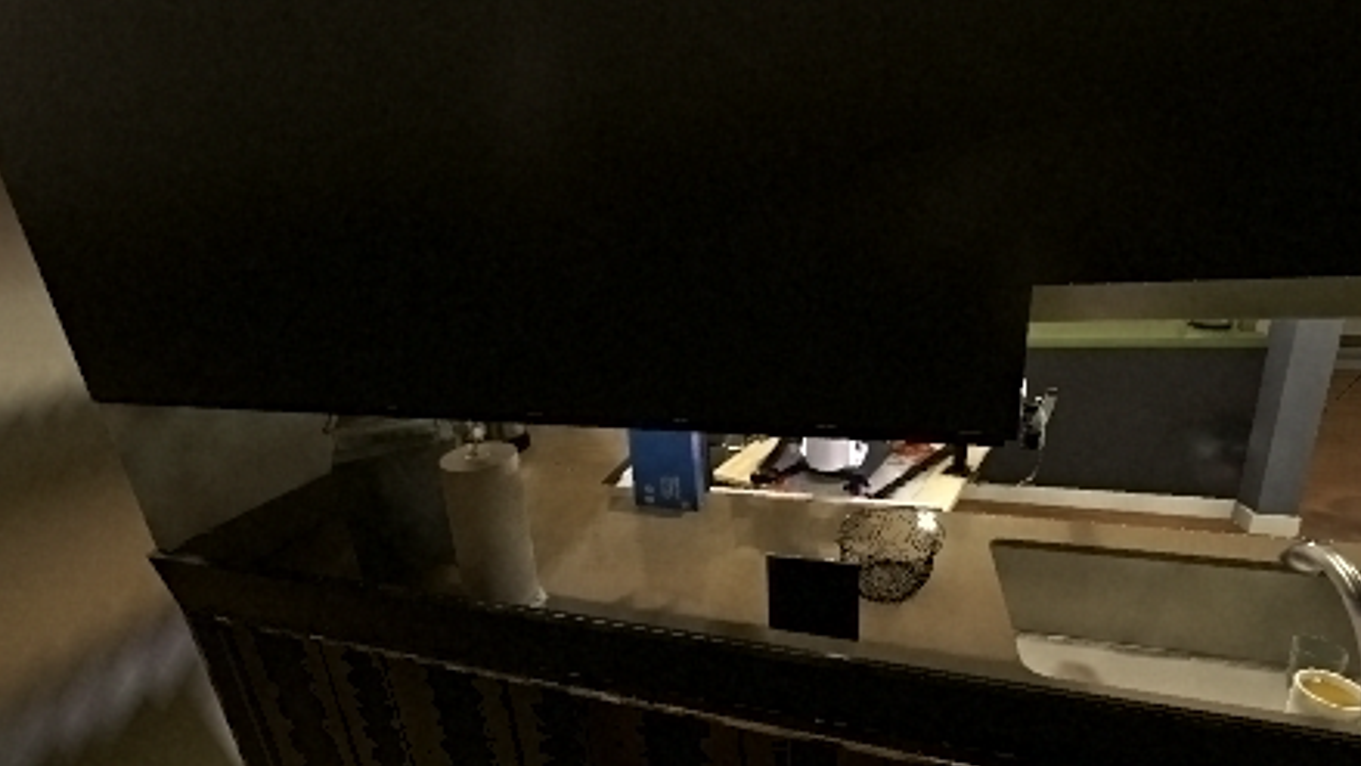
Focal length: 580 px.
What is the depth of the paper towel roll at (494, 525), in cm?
94.8
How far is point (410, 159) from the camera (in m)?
0.715
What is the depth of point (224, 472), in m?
1.277
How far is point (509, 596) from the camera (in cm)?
103.4
